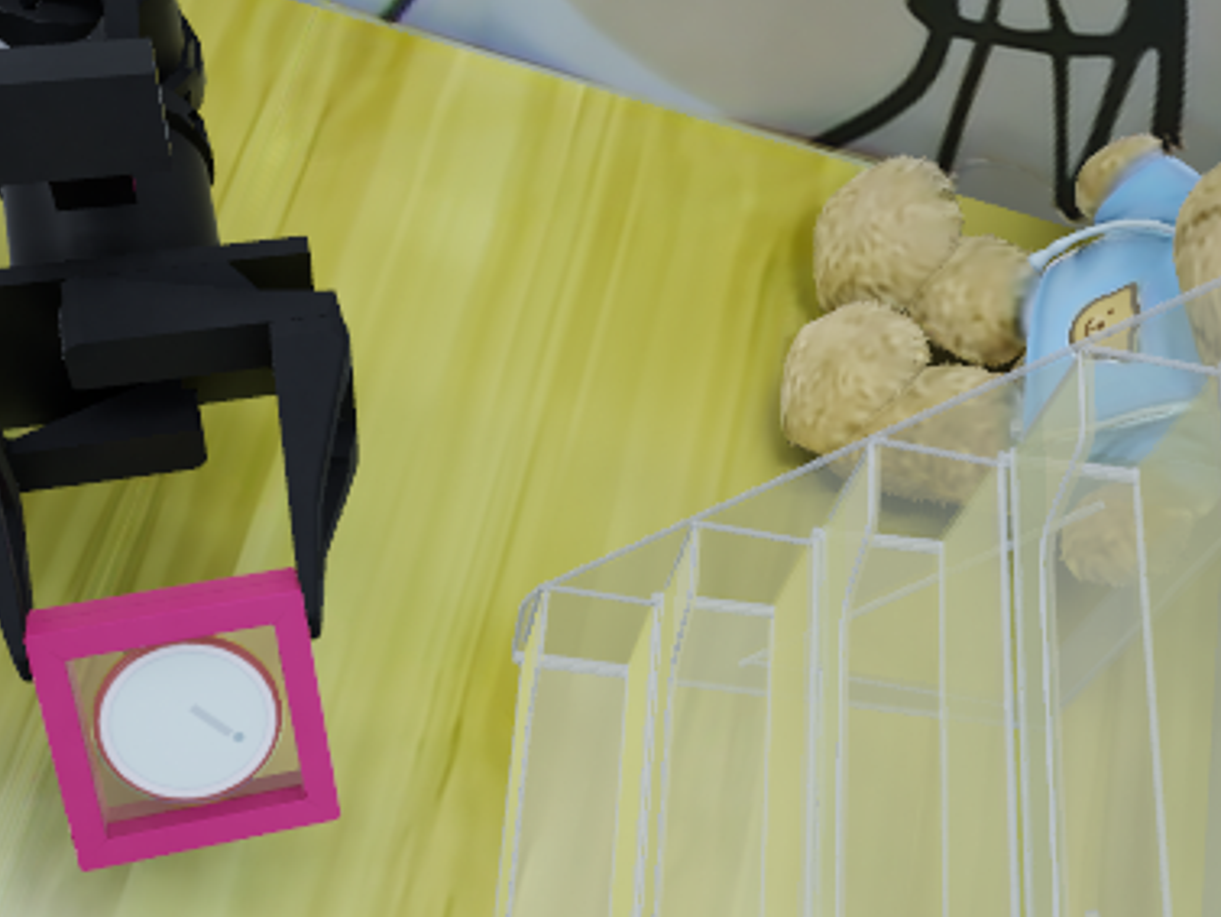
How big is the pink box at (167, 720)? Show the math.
Actual size ≈ 6.7 cm
Edges: (48, 742), (320, 693)
Size in the image = sqrt((320 - 48)^2 + (742 - 693)^2) = 276 px
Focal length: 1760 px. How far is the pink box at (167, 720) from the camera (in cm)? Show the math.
Depth = focal length * actual size / size in the image = 1760 * 6.7 / 276 = 42.7 cm
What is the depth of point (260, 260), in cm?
47.3
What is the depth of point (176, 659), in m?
0.455
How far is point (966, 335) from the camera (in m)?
0.768
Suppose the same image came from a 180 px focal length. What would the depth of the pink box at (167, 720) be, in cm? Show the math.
Depth = focal length * actual size / size in the image = 180 * 6.7 / 276 = 4.4 cm
